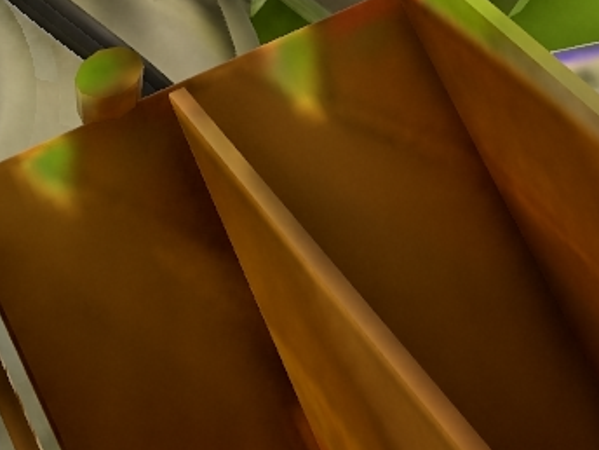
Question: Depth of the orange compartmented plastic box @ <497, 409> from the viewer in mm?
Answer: Around 152 millimeters.

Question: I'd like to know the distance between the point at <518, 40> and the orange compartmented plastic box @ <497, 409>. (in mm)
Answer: Around 39 millimeters.

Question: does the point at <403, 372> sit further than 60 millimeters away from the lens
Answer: Yep.

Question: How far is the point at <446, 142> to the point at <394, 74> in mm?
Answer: Around 9 millimeters.

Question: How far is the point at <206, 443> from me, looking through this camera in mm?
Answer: Around 148 millimeters.

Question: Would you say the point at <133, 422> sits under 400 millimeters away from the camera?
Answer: Yep.

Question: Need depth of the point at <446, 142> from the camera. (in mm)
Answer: Around 156 millimeters.

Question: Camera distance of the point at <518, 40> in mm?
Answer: Around 134 millimeters.

